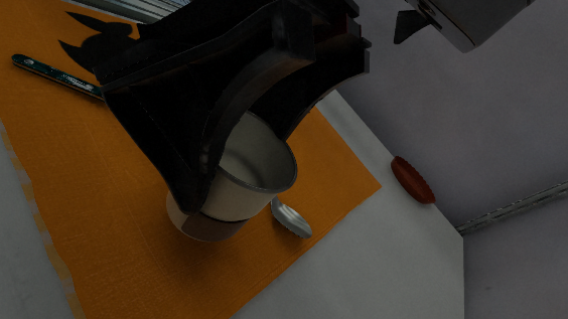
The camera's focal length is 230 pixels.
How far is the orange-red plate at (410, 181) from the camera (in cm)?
69.4
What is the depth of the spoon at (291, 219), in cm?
27.3
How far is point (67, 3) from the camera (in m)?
0.29
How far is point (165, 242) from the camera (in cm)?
19.5
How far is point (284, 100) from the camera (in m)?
0.17
